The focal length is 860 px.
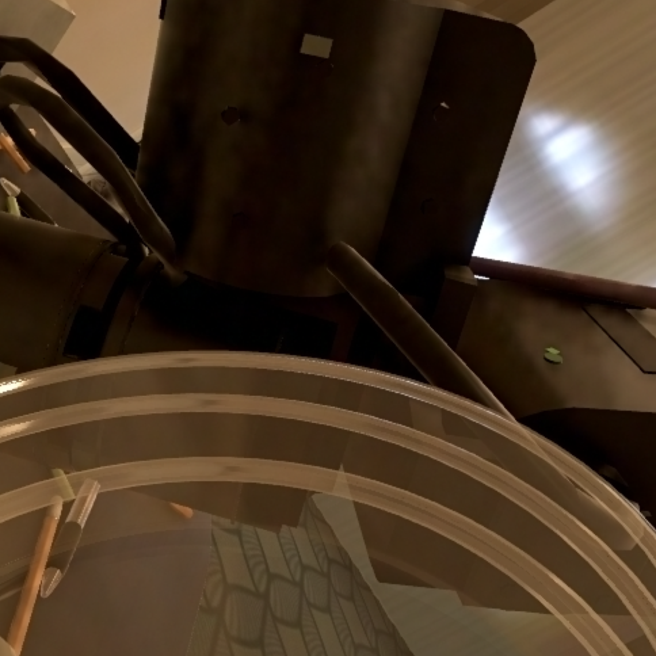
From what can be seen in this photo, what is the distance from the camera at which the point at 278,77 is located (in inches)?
5.90

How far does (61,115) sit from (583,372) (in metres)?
0.127

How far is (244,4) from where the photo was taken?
0.480 ft

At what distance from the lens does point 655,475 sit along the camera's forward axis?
199 mm

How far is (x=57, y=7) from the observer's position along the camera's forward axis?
21.6cm

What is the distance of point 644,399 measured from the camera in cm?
19.5

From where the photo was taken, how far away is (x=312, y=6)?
14.5 centimetres

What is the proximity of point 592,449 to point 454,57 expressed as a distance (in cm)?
8.9

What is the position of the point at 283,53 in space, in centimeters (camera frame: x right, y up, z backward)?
(-0.8, 4.8, -14.8)

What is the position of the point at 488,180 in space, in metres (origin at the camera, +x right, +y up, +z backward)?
(0.032, 0.030, -0.176)

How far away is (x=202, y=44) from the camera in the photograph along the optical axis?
15.3cm

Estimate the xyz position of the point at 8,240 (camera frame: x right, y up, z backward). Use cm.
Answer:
(-7.3, 2.0, -19.1)

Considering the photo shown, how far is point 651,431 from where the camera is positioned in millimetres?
193

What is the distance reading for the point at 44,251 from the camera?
0.625 ft
